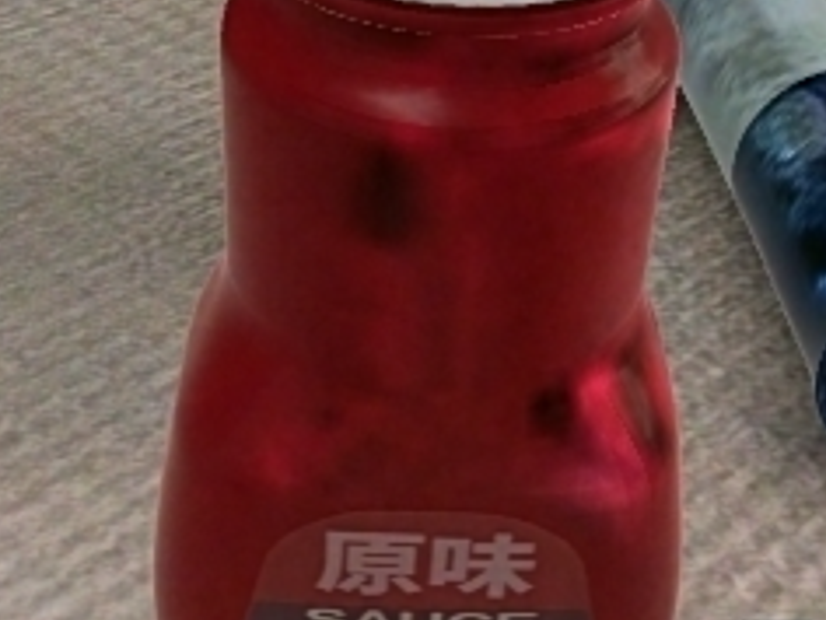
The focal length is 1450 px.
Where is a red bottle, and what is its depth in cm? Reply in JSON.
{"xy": [376, 530], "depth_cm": 14.7}
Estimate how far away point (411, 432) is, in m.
0.139
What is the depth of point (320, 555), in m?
0.150
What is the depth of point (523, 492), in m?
0.144
